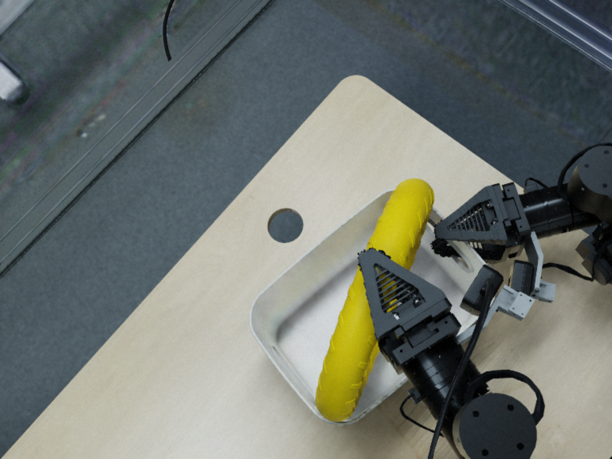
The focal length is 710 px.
Estimate the camera's range to pixel (x=325, y=86). [inches]
Answer:
The camera is separated from pixel (x=325, y=86) by 68.7 in.
Please report the distance between the lens and pixel (x=583, y=453). [inches]
Answer:
Pixel (x=583, y=453) lies at roughly 34.6 in from the camera.
Where along the depth axis is pixel (x=92, y=212), counting from the camera (inches)?
Answer:
Seen from the camera, pixel (x=92, y=212) lies at a depth of 67.5 in.
